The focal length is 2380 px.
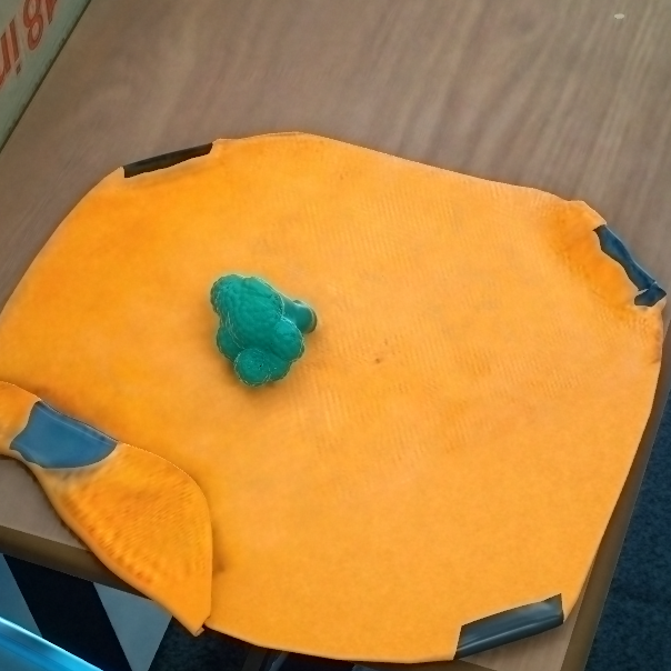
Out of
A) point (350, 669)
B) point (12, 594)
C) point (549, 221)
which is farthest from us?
point (12, 594)

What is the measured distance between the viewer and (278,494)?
1.02m

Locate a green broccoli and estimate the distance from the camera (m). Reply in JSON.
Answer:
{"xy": [262, 352], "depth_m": 1.046}

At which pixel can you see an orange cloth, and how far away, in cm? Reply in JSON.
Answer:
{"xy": [523, 367], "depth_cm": 107.6}

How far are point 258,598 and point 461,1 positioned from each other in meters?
0.39

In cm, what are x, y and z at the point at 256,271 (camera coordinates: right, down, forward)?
(-3.7, -3.0, 110.7)

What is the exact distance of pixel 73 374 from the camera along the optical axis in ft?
3.48

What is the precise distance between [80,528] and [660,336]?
11.14 inches

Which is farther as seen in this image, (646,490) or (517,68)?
(646,490)

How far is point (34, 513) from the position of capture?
39.88 inches

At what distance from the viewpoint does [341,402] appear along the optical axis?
105.7 cm

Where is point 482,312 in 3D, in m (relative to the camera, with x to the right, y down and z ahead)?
(0.068, -0.010, 1.096)

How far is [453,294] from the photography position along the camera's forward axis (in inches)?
43.42

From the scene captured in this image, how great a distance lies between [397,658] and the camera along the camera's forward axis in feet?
3.18

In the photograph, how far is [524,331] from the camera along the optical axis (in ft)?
3.58

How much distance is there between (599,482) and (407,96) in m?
0.26

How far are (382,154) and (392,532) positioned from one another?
0.741ft

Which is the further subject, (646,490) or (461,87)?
(646,490)

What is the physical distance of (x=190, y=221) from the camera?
112.6 centimetres
